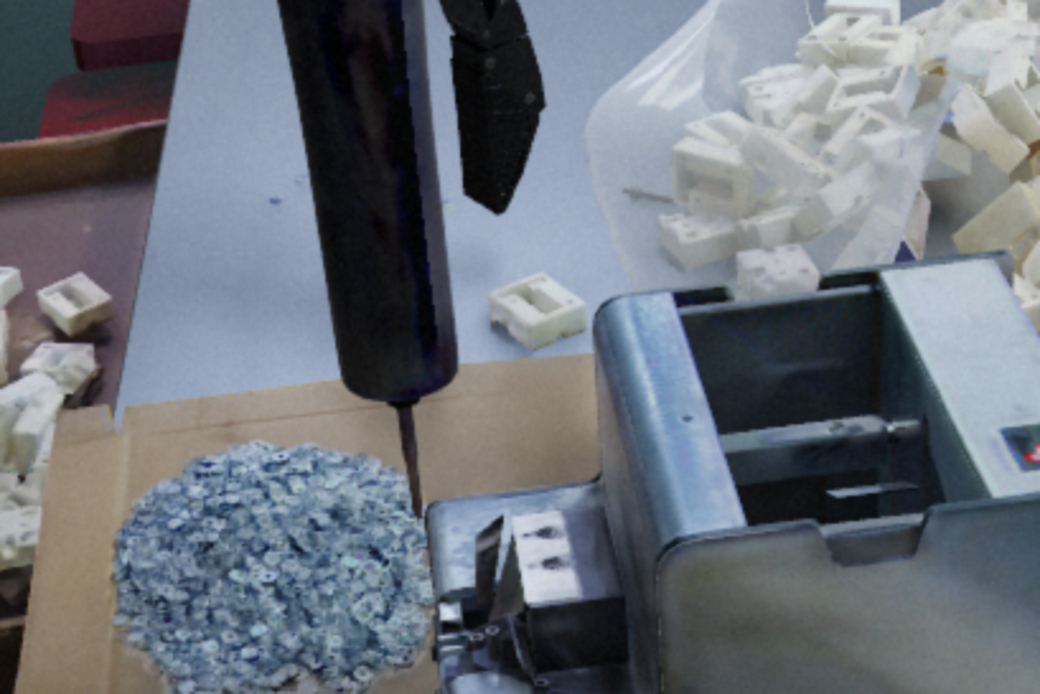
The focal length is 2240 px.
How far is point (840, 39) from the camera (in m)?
1.078
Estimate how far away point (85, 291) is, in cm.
119.0
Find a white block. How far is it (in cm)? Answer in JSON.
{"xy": [545, 313], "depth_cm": 94.4}
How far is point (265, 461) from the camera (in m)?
0.823
